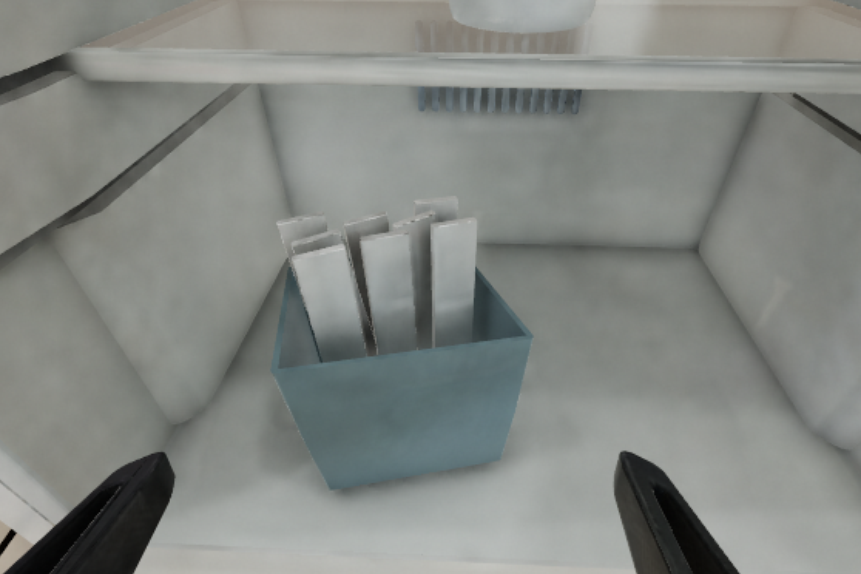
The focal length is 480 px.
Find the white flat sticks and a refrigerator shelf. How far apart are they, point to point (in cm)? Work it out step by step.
White flat sticks: pixel (377, 312), depth: about 18.4 cm
Refrigerator shelf: pixel (301, 27), depth: about 17.7 cm
Gap in the image plane: about 10.9 cm
Depth gap = 18.4 - 17.7 = 0.7 cm
Straight-line distance = sqrt(gap in the image plane^2 + depth gap^2) = sqrt(10.9^2 + 0.7^2) = 10.9 cm
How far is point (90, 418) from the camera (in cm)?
17.3
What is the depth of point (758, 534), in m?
0.188
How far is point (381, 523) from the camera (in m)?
0.191
